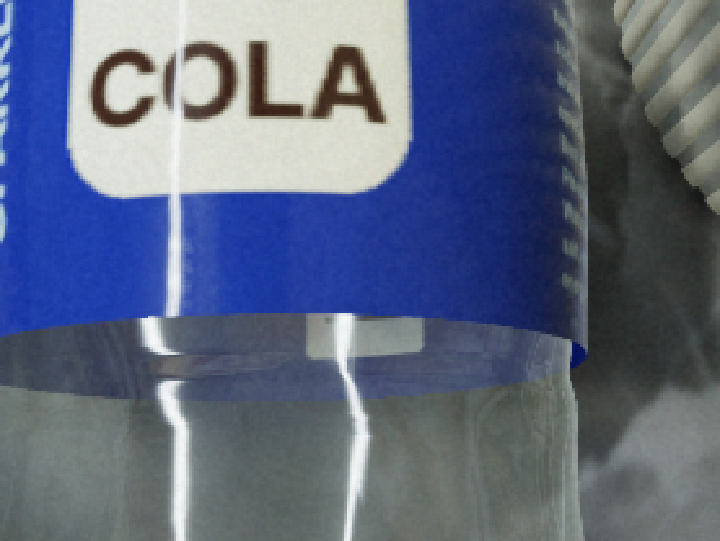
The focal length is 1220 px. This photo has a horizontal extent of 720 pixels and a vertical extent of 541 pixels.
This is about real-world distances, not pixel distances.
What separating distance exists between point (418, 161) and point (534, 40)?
0.059 ft

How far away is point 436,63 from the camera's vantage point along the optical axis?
9.1 cm

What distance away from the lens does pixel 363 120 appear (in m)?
0.087

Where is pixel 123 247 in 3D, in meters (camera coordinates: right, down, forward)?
(-0.017, -0.002, 0.086)

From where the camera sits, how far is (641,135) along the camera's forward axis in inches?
5.93

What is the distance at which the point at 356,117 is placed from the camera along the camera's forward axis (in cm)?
8.7

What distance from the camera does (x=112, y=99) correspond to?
88 mm

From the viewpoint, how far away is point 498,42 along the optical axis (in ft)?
0.311

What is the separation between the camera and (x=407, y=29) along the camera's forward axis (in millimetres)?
90

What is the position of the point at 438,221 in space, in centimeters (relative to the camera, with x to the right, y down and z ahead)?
(0.6, -0.4, 8.9)

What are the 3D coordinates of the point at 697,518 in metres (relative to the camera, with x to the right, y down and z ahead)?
(0.039, 0.029, 0.142)

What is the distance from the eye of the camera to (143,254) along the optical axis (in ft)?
0.281

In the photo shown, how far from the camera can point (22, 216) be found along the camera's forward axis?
91mm
